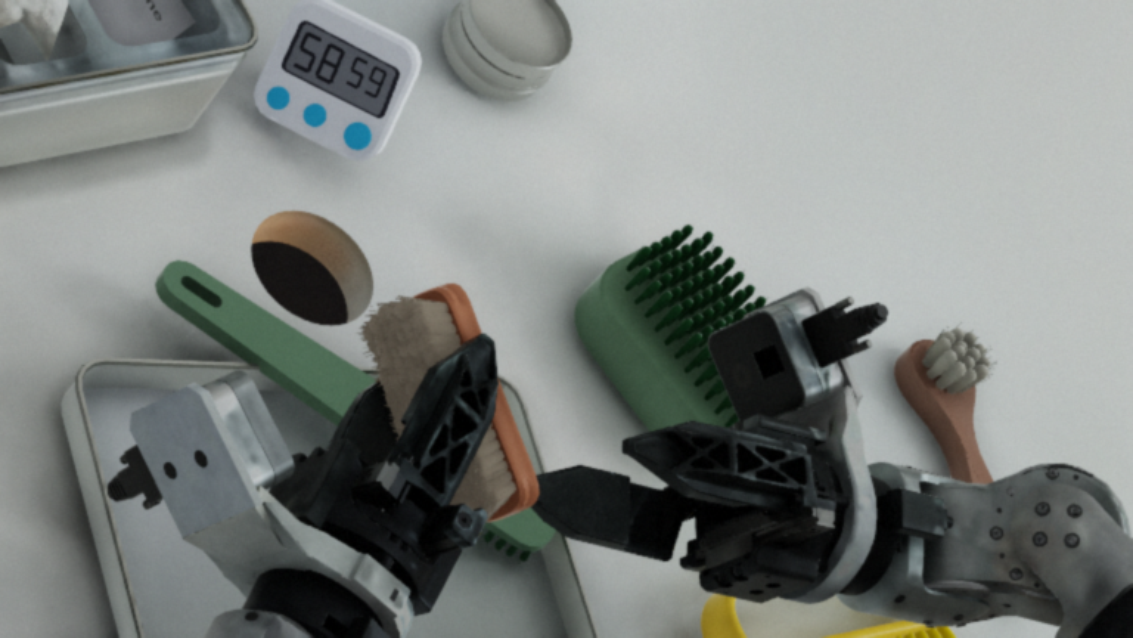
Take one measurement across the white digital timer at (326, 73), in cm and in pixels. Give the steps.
True span ≈ 6.3 cm
Opposite edges: (274, 47), (401, 110)
Span in pixels = √((401 - 274)² + (110 - 47)²) = 142 px
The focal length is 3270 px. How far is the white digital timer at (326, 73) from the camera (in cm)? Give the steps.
Depth = focal length × true span / span in pixels = 3270 × 6.3 / 142 = 145.1 cm
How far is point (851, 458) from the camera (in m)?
1.28
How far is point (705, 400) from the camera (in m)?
1.47
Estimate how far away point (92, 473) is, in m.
1.29
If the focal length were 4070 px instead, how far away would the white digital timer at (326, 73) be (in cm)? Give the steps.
Depth = focal length × true span / span in pixels = 4070 × 6.3 / 142 = 180.6 cm
